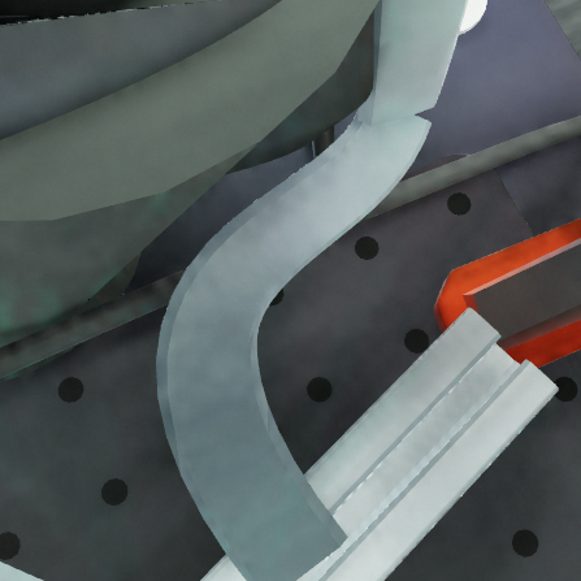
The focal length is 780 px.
Depth to the surface at column 412, row 419, please.

15.8 cm

Estimate the camera's range to the surface at column 529, row 4.

22.1 cm

How far is the surface at column 489, row 189 from the surface at column 426, row 256?

2.4 cm

Can you tell how far the surface at column 426, row 256 is from the camera?

19.0 cm

